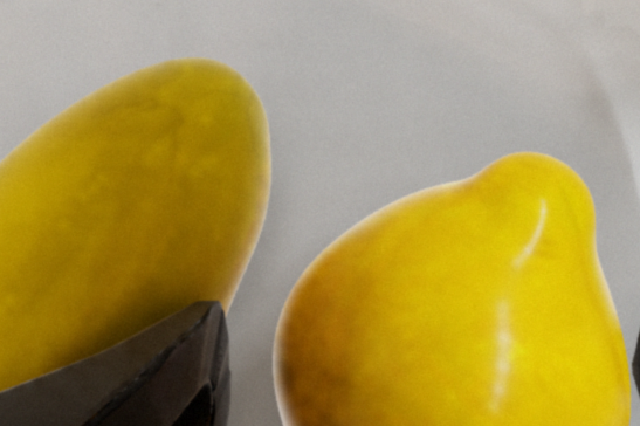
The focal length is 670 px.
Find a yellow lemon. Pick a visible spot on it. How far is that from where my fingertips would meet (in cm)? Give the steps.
Where the fingertips would meet: pixel (435, 341), depth: about 11.4 cm
Yellow lemon: pixel (412, 405), depth: about 7.9 cm
Forward = object depth - fingertip depth = 7.9 - 11.4 = -3.5 cm
Right of the fingertips: about -0.7 cm
Down from the fingertips: about 0.2 cm
Distance = sqrt(forward^2 + right^2 + down^2) = sqrt((-3.5)^2 + (-0.7)^2 + 0.2^2) = 3.6 cm
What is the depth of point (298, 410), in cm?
9.1
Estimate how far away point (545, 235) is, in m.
0.086
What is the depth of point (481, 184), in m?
0.092
